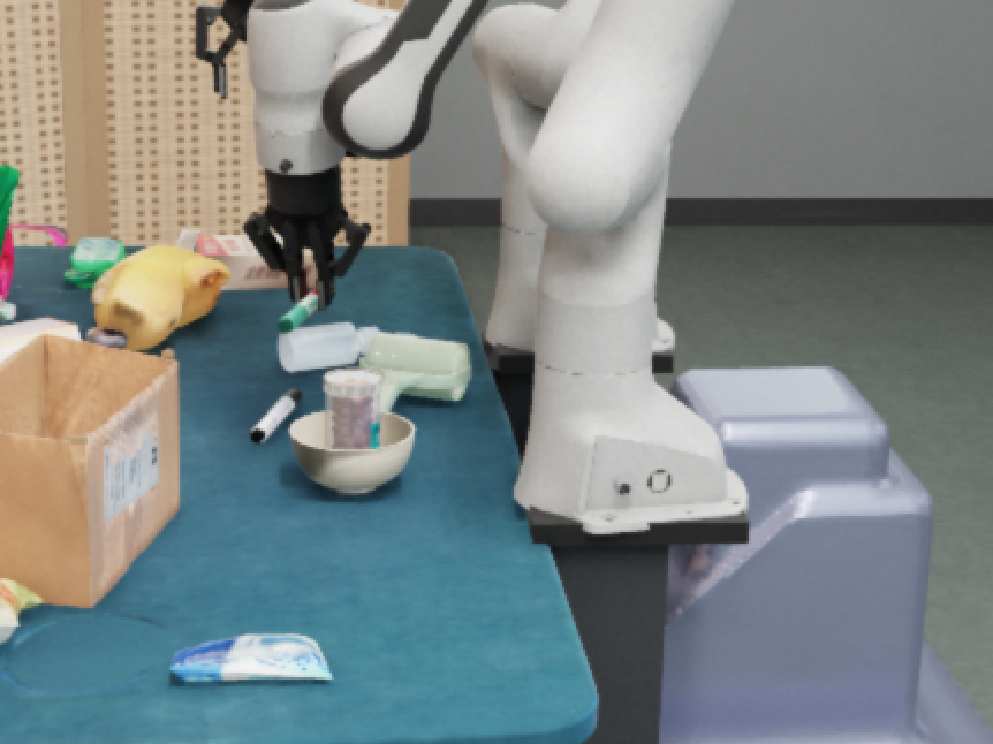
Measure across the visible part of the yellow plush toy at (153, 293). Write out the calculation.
Real size ≈ 17.7 cm
Edge pixels: (85, 336), (210, 258)
Size in the image = √((210 − 85)² + (336 − 258)²) = 147 px
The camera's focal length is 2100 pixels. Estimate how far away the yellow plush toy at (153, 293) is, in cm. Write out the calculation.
Distance from the camera = focal length × real size / size in the image = 2100 × 17.7 / 147 = 252.9 cm
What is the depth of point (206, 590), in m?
1.81
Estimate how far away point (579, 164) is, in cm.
180.1
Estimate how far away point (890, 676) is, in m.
2.29
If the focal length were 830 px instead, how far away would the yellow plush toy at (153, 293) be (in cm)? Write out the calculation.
Distance from the camera = focal length × real size / size in the image = 830 × 17.7 / 147 = 99.9 cm
